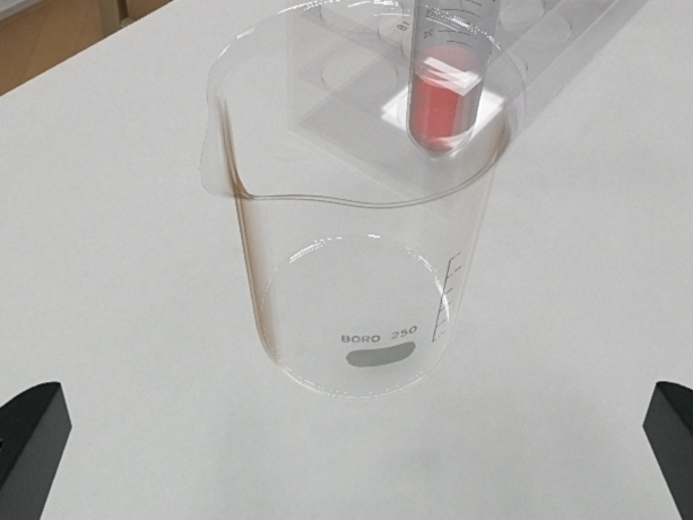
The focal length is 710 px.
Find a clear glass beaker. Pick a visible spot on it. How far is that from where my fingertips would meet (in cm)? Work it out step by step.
Where the fingertips would meet: at (358, 407), depth ≈ 11.7 cm
Clear glass beaker: at (388, 159), depth ≈ 23.5 cm
Forward = object depth − fingertip depth = 23.5 − 11.7 = 11.8 cm
Right of the fingertips ≈ 1.5 cm
Down from the fingertips ≈ -5.6 cm
Total distance = √(forward² + right² + down²) = √(11.8² + 1.5² + (-5.6)²) = 13.1 cm
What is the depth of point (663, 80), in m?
0.329
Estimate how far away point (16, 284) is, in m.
0.260
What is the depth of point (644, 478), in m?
0.214
